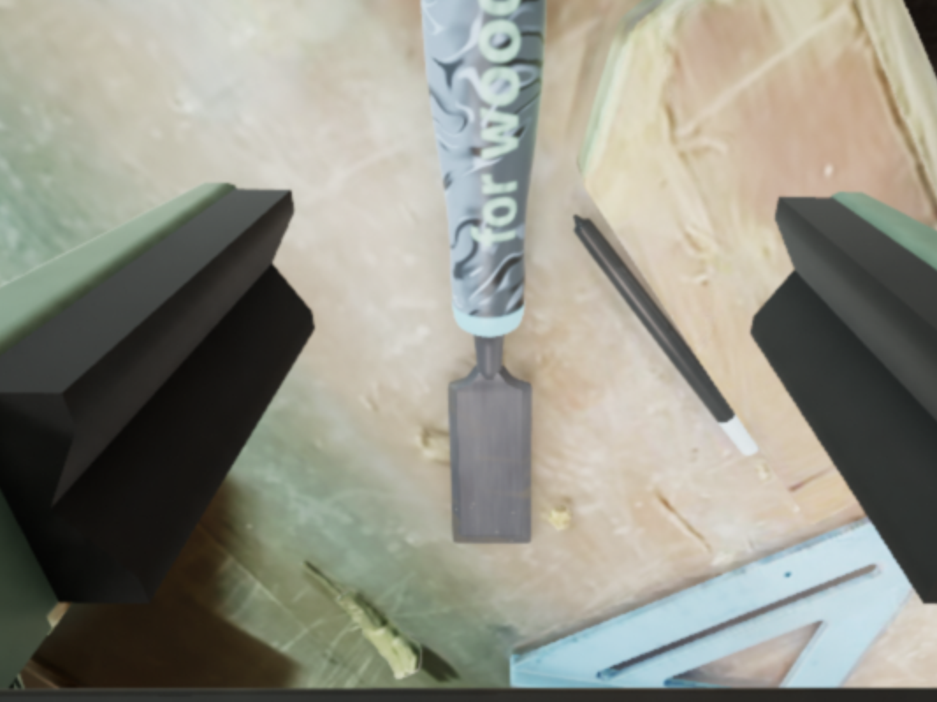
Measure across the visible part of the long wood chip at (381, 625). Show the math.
True span ≈ 4.9 cm
Endpoints: (361, 598), (416, 671)
Apparent span = sqrt((416 - 361)^2 + (671 - 598)^2) = 91 px
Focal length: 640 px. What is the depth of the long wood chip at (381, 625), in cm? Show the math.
Depth = focal length * true span / apparent span = 640 * 4.9 / 91 = 34.5 cm
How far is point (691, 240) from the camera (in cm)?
20.0
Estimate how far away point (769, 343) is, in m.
0.090
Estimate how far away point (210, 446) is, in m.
0.066
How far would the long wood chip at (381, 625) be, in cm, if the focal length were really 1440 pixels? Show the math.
Depth = focal length * true span / apparent span = 1440 * 4.9 / 91 = 77.5 cm
